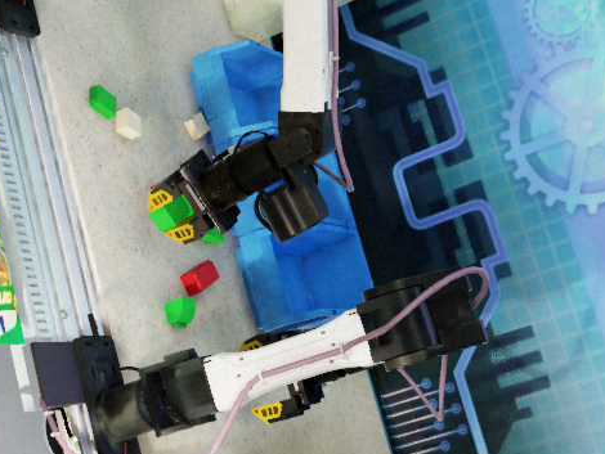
The image puts the green toy brick near 178,208 at a depth of 1.5 metres.
The direct distance between the spot at 587,431 and the spot at 241,174 works out to 0.8 metres.
The image puts the spot at 564,243 at a depth of 1.9 metres.
The camera depth at the spot at 241,174 is 1.4 metres.
The red toy brick near 197,282 sits 1.6 metres from the camera.
When the spot at 564,392 and the spot at 126,247 are compared by camera distance, the farther is the spot at 564,392.
From where the picture was taken, the spot at 588,208 is about 1.9 metres away.
The real-world distance between the spot at 588,208 and the green toy brick near 178,208 is approximately 0.8 metres.
